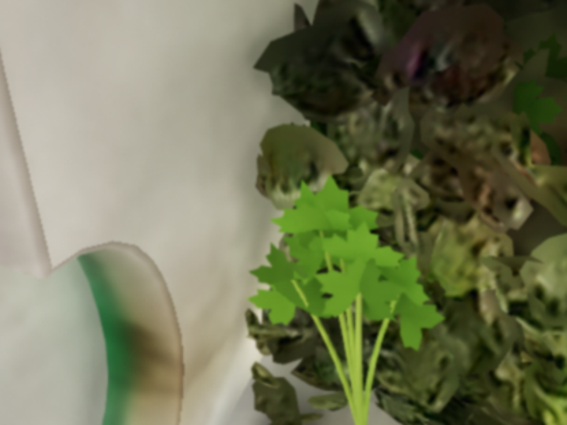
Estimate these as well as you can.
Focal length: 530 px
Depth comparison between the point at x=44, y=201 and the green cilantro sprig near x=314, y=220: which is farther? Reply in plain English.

Out of the point at x=44, y=201 and the green cilantro sprig near x=314, y=220, the one further from the camera is the green cilantro sprig near x=314, y=220.

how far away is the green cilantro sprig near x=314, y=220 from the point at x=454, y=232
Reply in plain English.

Between the point at x=454, y=232 and the green cilantro sprig near x=314, y=220, the distance is 54 mm.

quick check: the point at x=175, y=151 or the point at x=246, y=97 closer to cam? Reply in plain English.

The nearer to the camera, of the point at x=175, y=151 and the point at x=246, y=97, is the point at x=175, y=151.

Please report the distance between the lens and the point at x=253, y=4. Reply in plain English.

The picture puts the point at x=253, y=4 at a depth of 140 mm.

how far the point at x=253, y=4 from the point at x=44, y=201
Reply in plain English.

The point at x=44, y=201 lies at a distance from the point at x=253, y=4 of about 79 mm.

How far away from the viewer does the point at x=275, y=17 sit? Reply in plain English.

The point at x=275, y=17 has a depth from the camera of 156 mm.

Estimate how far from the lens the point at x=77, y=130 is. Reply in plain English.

From the viewpoint of this photo, the point at x=77, y=130 is 90 mm away.

